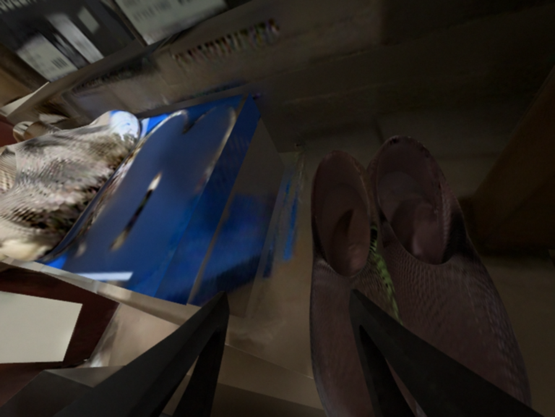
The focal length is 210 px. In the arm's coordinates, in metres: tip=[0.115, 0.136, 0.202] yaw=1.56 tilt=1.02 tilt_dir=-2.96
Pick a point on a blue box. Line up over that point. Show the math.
Blue box: at (230, 268)
Spot straight below the gripper: (325, 322)
Gap right in the picture ≈ -0.104 m
Gap up in the picture ≈ 0.061 m
Picture right, in the arm's axes = (cos(yaw), sin(yaw)) = (cos(1.56), sin(1.56)) = (0.011, 1.000)
Picture up, in the arm's axes = (-sin(yaw), cos(yaw)) = (-1.000, 0.011)
Move = gap right * picture right + gap up * picture up = -0.104 * (0.011, 1.000) + 0.061 * (-1.000, 0.011) = (-0.062, -0.103) m
Goal = tip + move = (0.115, 0.136) + (-0.062, -0.103) = (0.053, 0.033) m
Distance to move = sqrt((-0.062)^2 + (-0.103)^2) = 0.120 m
Already lined up (within 0.02 m)? 0.120 >= 0.02, so no
